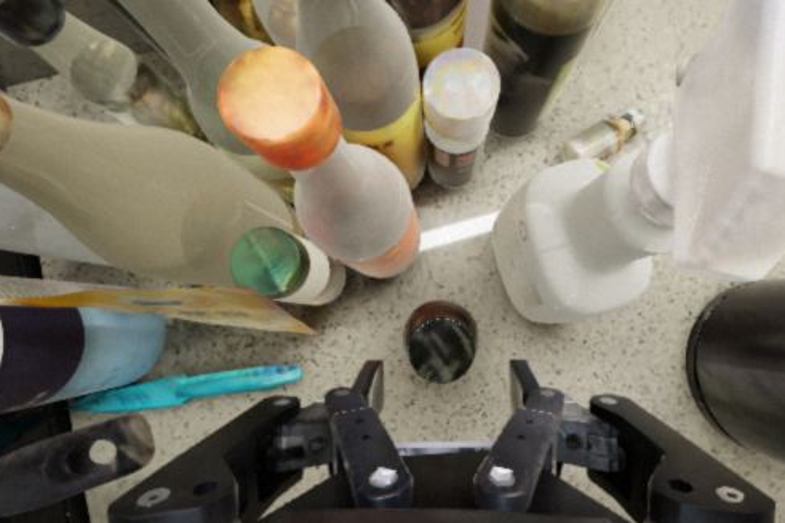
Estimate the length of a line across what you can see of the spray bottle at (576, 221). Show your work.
Physical size ≈ 8.7 cm
Edges: (557, 164), (607, 313)
Size in the image = √((607 − 557)² + (313 − 164)²) = 157 px
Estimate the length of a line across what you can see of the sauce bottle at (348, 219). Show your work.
Physical size ≈ 6.2 cm
Edges: (313, 244), (405, 180)
Size in the image = √((405 − 313)² + (244 − 180)²) = 112 px
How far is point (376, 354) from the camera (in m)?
0.354
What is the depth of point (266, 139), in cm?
12.0
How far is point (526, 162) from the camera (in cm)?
37.6
